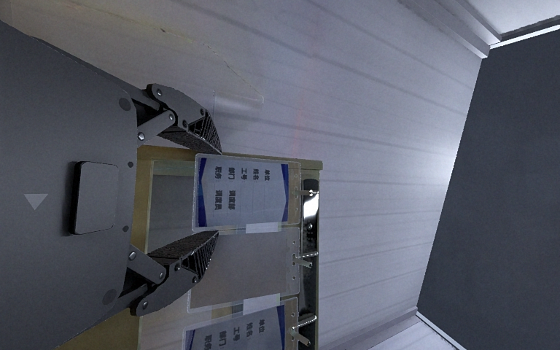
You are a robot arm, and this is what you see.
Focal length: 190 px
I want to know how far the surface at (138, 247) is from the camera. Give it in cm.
16.4 cm from the camera.
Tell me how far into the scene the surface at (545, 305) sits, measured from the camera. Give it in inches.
That's 41.9 in.
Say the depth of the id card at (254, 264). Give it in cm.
20.1 cm or so.
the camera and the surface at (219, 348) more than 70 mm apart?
Yes
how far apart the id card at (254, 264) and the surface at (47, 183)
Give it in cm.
About 18.3 cm apart.
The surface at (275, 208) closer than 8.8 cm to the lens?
No
